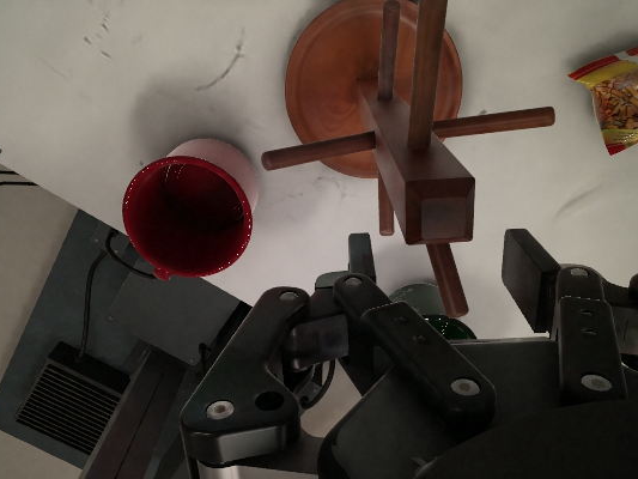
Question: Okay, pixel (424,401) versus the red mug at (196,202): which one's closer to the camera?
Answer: Pixel (424,401).

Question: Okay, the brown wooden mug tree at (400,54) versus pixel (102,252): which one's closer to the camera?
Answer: The brown wooden mug tree at (400,54).

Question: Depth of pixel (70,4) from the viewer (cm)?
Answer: 44.8 centimeters, roughly.

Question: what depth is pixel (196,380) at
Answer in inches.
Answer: That's 44.8 inches.

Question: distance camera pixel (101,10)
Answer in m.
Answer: About 0.450 meters from the camera.

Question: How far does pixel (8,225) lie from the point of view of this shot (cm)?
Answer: About 112.5 centimeters from the camera.

